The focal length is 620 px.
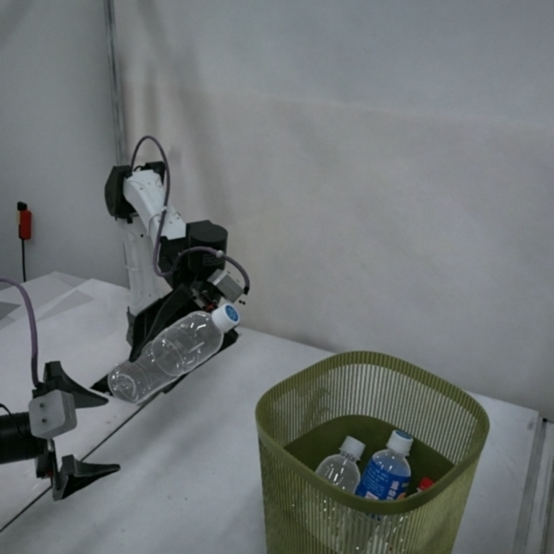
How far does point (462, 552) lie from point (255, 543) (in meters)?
0.309

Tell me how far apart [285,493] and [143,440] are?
1.625 feet

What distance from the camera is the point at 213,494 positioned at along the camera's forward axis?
1024 mm

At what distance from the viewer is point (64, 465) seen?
692mm

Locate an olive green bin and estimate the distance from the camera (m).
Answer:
(431, 530), 0.689 m

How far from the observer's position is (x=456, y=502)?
71.6 cm

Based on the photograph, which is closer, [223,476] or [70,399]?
[70,399]

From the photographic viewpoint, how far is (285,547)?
30.12 inches

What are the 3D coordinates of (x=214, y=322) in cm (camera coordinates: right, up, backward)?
(-7.9, -5.7, -78.5)

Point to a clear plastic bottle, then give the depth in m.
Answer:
[154,365], 0.812 m

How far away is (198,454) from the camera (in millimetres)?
1110

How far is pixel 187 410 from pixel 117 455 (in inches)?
6.75

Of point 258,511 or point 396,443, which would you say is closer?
point 396,443

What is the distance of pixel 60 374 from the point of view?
750mm

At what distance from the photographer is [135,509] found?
99.0 cm

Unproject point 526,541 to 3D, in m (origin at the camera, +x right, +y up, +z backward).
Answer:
(0.389, -0.413, -0.972)

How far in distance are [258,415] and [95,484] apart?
44.1 centimetres

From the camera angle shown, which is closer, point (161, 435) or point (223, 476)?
point (223, 476)

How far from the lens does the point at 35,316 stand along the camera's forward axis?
5.024ft
